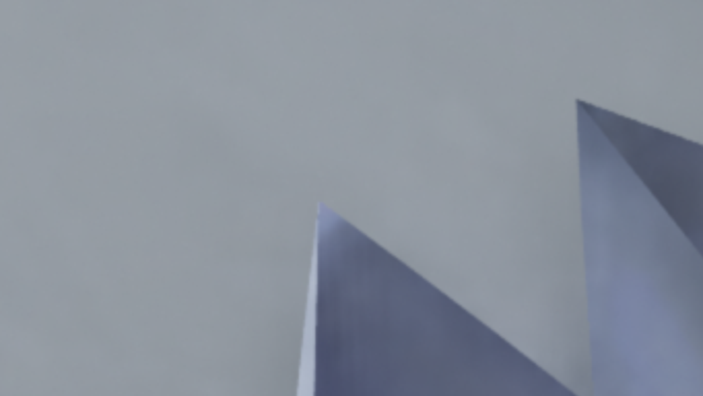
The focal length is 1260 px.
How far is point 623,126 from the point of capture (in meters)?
0.16

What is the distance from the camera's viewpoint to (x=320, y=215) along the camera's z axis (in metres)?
0.12

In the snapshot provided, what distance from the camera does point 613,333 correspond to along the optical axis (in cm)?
17.6

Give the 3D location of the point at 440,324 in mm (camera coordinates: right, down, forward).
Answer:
(9, 13, 130)

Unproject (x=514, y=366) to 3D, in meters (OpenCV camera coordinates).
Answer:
(0.017, 0.018, 0.134)

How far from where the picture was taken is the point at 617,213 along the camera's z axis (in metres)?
0.16

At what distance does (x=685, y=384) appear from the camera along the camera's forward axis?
172mm

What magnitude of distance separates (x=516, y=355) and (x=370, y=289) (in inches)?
0.74

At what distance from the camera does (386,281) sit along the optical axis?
0.410 ft

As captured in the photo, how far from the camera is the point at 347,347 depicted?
0.431 feet

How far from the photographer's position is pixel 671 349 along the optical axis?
0.17 m

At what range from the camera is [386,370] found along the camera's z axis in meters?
0.13

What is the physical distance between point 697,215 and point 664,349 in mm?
28

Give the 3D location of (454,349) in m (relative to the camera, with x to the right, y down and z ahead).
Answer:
(0.011, 0.016, 0.132)
